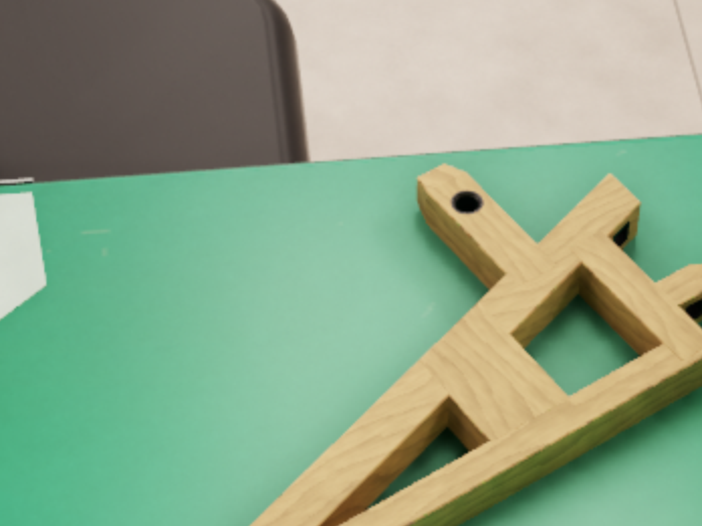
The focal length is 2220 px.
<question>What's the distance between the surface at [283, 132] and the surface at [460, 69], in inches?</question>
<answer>16.8 inches.</answer>
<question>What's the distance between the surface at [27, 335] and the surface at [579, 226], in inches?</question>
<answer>6.3 inches.</answer>
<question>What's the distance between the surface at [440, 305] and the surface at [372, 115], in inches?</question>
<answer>47.8 inches.</answer>
